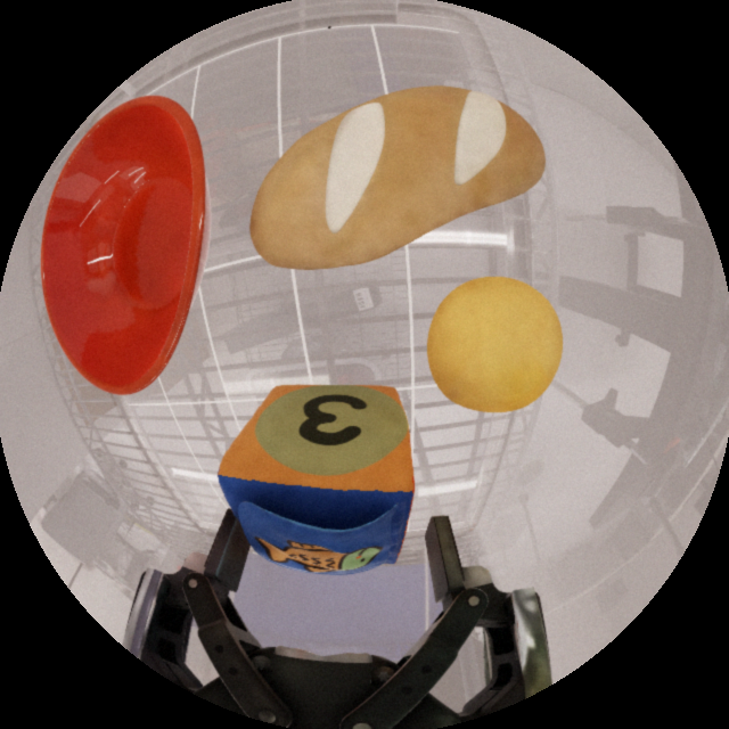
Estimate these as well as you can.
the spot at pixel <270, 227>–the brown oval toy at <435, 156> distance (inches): 2.5
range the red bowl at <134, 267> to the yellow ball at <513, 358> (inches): 8.6
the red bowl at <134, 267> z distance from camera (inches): 4.5
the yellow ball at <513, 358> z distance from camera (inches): 3.1
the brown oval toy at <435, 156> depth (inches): 2.4
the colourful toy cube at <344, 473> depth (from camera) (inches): 3.3
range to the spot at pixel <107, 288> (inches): 4.3
